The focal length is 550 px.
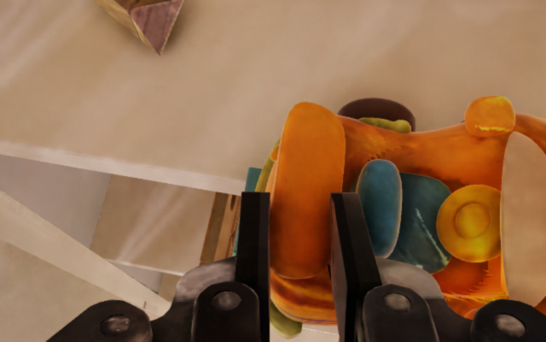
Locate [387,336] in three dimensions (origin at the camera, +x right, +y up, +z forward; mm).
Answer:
(19, -27, 92)

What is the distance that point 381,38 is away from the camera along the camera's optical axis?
9.65 inches

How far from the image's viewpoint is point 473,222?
0.492ft

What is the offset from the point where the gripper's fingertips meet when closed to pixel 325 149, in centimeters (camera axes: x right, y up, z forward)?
(0.7, 2.0, 0.4)

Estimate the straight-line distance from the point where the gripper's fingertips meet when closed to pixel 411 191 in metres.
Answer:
0.039

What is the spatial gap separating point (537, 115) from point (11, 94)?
22.5 centimetres

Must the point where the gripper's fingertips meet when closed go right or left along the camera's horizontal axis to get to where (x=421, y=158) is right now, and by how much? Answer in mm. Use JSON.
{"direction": "right", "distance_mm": 38}

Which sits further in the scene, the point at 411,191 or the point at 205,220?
the point at 205,220

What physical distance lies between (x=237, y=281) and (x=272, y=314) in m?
0.061

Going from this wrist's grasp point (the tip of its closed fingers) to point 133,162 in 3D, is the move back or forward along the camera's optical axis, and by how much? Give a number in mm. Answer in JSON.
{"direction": "forward", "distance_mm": 83}

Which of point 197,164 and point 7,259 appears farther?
point 7,259

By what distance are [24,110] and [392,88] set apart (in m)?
0.159

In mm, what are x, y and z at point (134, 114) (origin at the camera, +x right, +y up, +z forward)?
(-59, 24, 235)

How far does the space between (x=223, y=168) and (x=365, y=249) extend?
11.7 centimetres

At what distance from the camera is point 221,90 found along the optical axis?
23.8 centimetres

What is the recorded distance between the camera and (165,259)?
0.500 metres

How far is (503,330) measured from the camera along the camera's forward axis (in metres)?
0.092

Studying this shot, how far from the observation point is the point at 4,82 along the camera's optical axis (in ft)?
0.794

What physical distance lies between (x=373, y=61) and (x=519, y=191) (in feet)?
0.391

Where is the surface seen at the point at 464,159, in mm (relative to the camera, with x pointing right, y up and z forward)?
(57, 3, 163)

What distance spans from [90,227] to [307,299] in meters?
0.394

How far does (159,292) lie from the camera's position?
0.776m

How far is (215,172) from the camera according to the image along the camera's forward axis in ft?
0.738

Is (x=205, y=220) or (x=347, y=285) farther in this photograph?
(x=205, y=220)

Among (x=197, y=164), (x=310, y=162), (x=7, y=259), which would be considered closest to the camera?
(x=310, y=162)

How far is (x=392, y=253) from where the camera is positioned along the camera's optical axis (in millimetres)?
156

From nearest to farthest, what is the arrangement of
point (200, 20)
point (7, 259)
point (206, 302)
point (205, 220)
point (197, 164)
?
point (206, 302)
point (197, 164)
point (200, 20)
point (7, 259)
point (205, 220)
